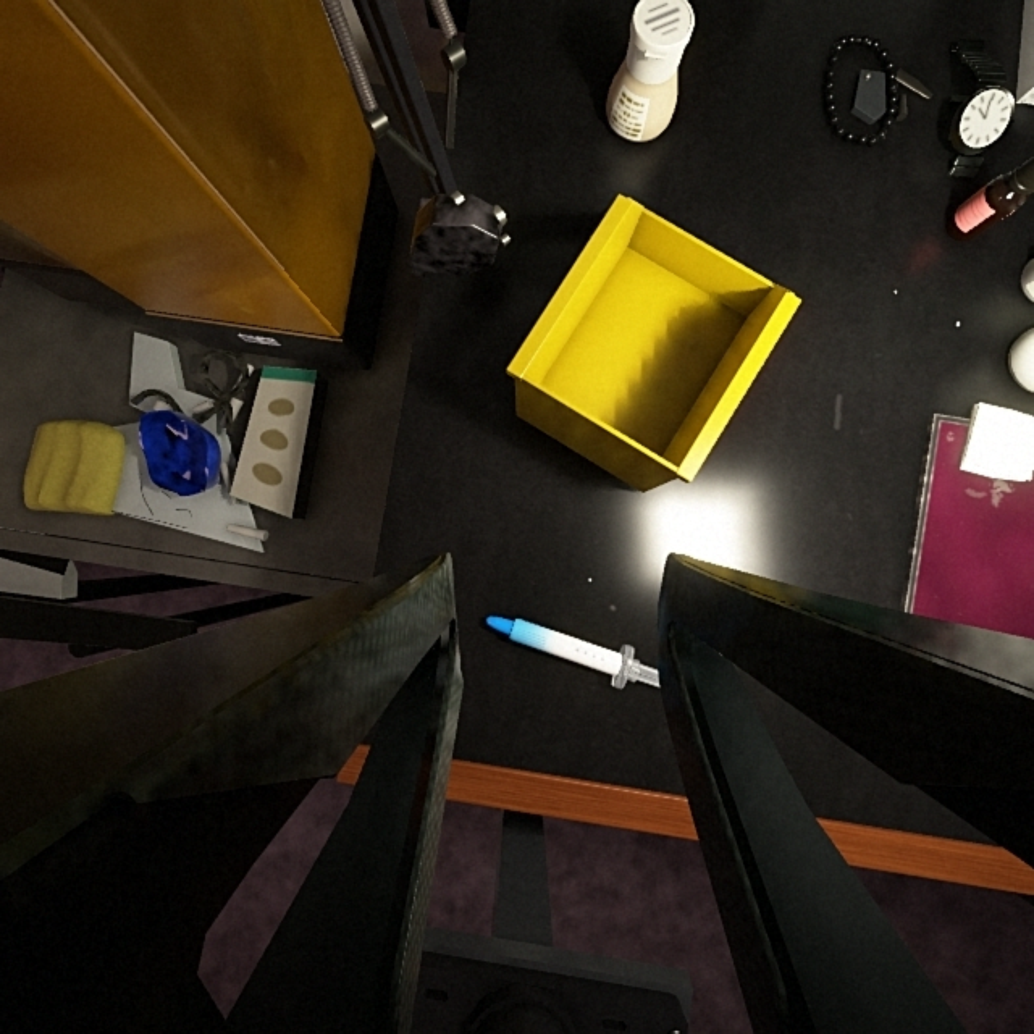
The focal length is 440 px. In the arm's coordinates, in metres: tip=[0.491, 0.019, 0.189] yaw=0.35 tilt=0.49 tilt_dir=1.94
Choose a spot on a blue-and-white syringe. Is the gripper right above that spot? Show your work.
Blue-and-white syringe: pixel (522, 629)
Where the gripper would land: (529, 555)
Gap right in the image ≈ -0.005 m
Gap up in the image ≈ -0.049 m
Image right, in the arm's axes = (cos(yaw), sin(yaw)) = (cos(0.35), sin(0.35)) = (0.939, 0.343)
Image up, in the arm's axes = (-sin(yaw), cos(yaw)) = (-0.343, 0.939)
Move = gap right * image right + gap up * image up = -0.005 * (0.939, 0.343) + (-0.049) * (-0.343, 0.939) = (0.012, -0.048) m
Goal = tip + move = (0.491, 0.019) + (0.012, -0.048) = (0.503, -0.029) m
Length of the move = sqrt(0.012^2 + (-0.048)^2) = 0.049 m
Lined up (within 0.02 m)? 0.049 >= 0.02, so no
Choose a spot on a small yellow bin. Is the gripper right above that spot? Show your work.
Small yellow bin: pixel (624, 386)
Where the gripper would land: (529, 555)
Gap right in the image ≈ 0.069 m
Gap up in the image ≈ 0.121 m
Image right, in the arm's axes = (cos(yaw), sin(yaw)) = (cos(0.35), sin(0.35)) = (0.939, 0.343)
Image up, in the arm's axes = (-sin(yaw), cos(yaw)) = (-0.343, 0.939)
Move = gap right * image right + gap up * image up = 0.069 * (0.939, 0.343) + 0.121 * (-0.343, 0.939) = (0.023, 0.137) m
Goal = tip + move = (0.491, 0.019) + (0.023, 0.137) = (0.514, 0.156) m
Length of the move = sqrt(0.023^2 + 0.137^2) = 0.139 m
Lined up (within 0.02 m)? 0.139 >= 0.02, so no
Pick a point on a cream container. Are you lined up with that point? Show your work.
Cream container: pixel (648, 112)
Where the gripper would land: (529, 555)
Gap right in the image ≈ 0.084 m
Gap up in the image ≈ 0.310 m
Image right, in the arm's axes = (cos(yaw), sin(yaw)) = (cos(0.35), sin(0.35)) = (0.939, 0.343)
Image up, in the arm's axes = (-sin(yaw), cos(yaw)) = (-0.343, 0.939)
Move = gap right * image right + gap up * image up = 0.084 * (0.939, 0.343) + 0.310 * (-0.343, 0.939) = (-0.027, 0.320) m
Goal = tip + move = (0.491, 0.019) + (-0.027, 0.320) = (0.464, 0.339) m
Length of the move = sqrt((-0.027)^2 + 0.320^2) = 0.321 m
Lined up (within 0.02 m)? 0.321 >= 0.02, so no
